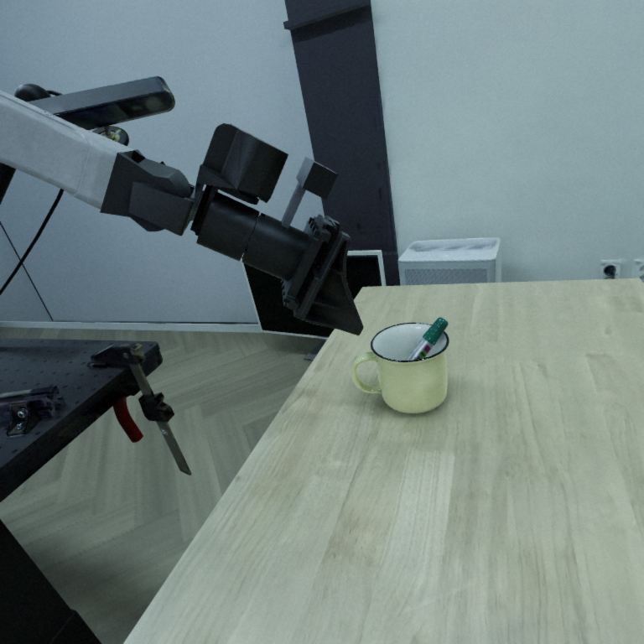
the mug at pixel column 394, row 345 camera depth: 559 mm.
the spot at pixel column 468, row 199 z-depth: 1672 mm.
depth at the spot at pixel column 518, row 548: 346 mm.
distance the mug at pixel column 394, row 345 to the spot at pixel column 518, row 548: 274 mm.
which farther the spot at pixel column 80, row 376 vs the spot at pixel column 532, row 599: The spot at pixel column 80, row 376.
